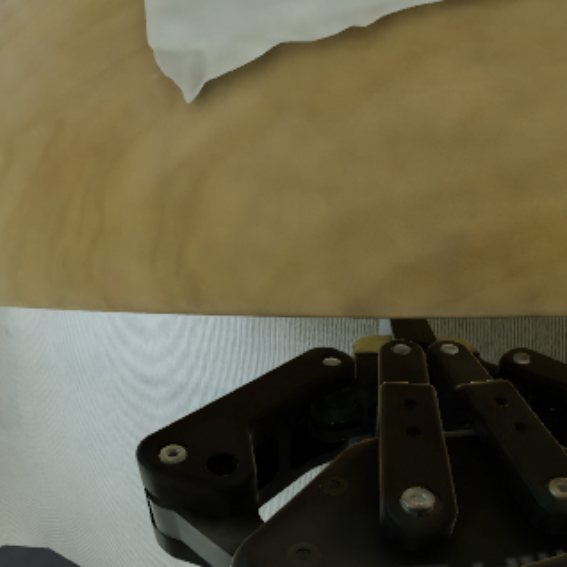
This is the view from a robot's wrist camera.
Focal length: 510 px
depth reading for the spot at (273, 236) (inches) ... 4.5
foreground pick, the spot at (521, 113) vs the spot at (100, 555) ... spot at (521, 113)
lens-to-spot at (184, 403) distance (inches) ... 45.2
